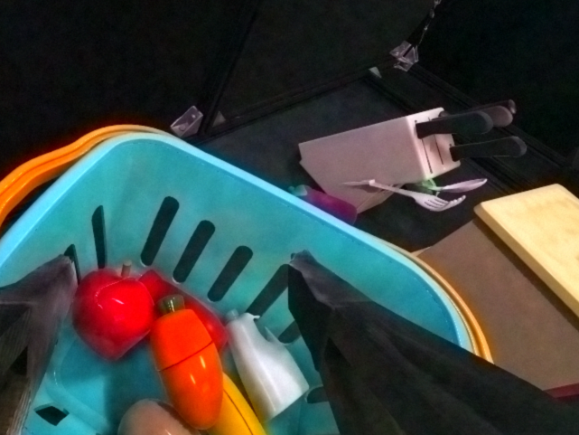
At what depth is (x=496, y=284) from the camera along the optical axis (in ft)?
1.32

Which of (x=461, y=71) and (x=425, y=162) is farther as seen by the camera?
(x=461, y=71)

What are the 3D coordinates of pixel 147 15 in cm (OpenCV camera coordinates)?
(-10.8, -15.4, 22.5)

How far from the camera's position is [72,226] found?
0.18m

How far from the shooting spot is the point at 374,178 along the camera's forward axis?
1.368 ft

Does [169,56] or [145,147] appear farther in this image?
[169,56]

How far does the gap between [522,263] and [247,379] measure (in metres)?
0.25

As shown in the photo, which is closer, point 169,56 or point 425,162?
point 169,56

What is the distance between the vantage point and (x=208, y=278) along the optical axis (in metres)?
0.29

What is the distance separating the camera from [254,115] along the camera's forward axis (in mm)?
467

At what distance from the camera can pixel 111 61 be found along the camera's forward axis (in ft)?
0.76

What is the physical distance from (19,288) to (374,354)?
85mm

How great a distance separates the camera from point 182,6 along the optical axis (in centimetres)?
24.6

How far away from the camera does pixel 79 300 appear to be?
0.684ft

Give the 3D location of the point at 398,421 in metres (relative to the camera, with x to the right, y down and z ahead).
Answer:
(0.015, 0.034, 0.078)

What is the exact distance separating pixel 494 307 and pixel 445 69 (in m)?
0.59

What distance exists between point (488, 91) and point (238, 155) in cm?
62.4
